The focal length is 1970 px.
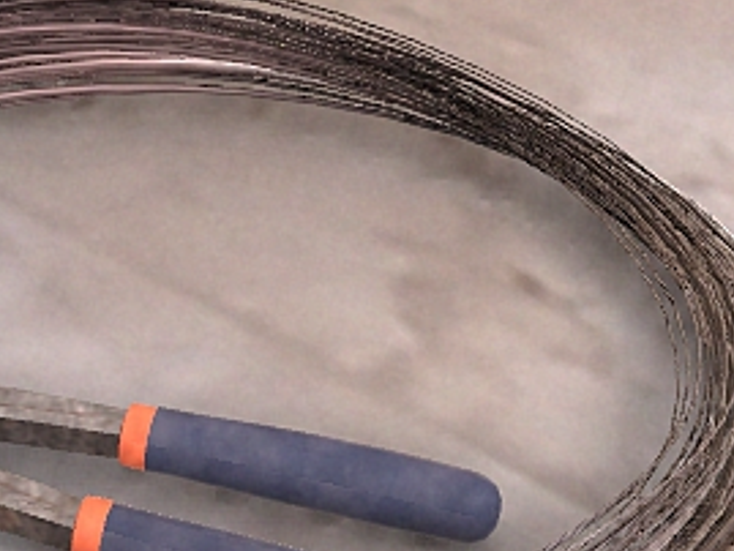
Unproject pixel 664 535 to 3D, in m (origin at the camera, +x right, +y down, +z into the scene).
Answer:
(0.060, 0.052, 0.398)

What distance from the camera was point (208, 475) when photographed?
0.419 metres

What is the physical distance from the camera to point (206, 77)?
545mm

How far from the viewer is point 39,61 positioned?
532mm

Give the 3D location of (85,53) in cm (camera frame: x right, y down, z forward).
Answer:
(-7.6, -6.0, 53.4)

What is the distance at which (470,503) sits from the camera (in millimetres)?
412

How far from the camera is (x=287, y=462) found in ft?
1.360

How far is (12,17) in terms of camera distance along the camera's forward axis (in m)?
0.527

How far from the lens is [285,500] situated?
0.420 m

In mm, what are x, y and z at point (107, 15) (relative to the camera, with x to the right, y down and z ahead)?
(-70, -70, 530)

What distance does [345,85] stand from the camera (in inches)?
21.10

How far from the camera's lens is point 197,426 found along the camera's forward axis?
417mm
